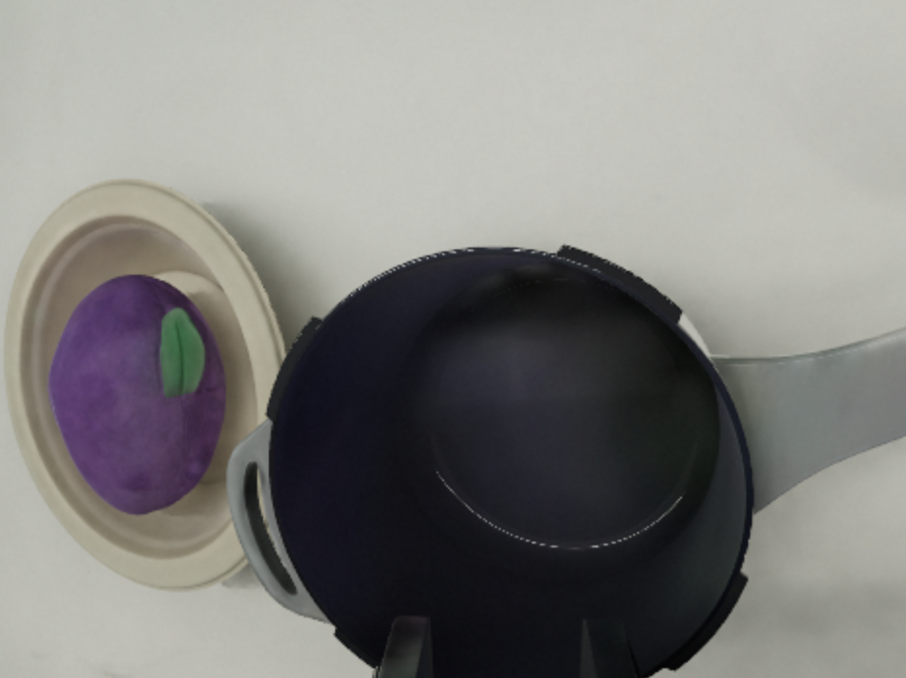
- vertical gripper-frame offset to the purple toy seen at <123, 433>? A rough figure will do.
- up by 2 cm
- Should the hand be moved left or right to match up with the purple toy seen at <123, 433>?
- left
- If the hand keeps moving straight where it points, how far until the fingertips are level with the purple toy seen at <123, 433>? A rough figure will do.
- 9 cm
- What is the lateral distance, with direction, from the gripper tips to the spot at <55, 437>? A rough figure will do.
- left by 19 cm
